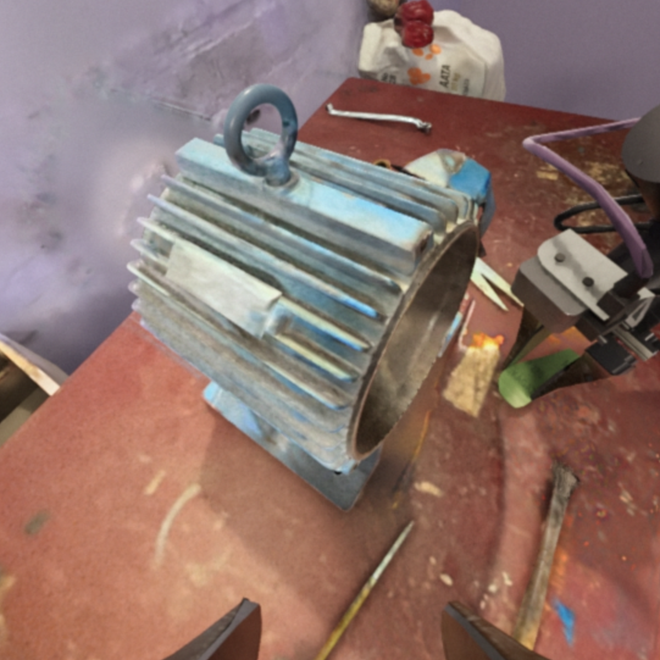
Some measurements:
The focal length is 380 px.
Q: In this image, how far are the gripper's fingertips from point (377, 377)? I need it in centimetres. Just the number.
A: 22.5
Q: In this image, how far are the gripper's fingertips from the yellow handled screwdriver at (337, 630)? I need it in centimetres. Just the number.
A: 22.4
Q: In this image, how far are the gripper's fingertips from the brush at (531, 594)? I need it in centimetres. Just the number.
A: 24.2
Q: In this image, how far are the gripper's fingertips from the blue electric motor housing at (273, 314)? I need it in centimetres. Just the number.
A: 11.6
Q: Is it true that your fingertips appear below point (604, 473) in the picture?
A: yes
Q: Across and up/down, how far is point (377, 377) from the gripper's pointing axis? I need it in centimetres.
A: 3.0 right; 4.6 down
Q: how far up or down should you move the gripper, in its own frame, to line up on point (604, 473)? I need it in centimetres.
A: 11.4 down
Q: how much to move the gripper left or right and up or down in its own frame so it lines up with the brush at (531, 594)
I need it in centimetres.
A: 13.0 right; 16.2 down
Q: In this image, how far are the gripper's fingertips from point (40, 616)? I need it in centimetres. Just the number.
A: 35.9
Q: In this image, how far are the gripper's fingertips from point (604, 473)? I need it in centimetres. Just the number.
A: 30.4
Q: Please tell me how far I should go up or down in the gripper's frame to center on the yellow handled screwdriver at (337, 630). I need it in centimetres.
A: 18.9 down
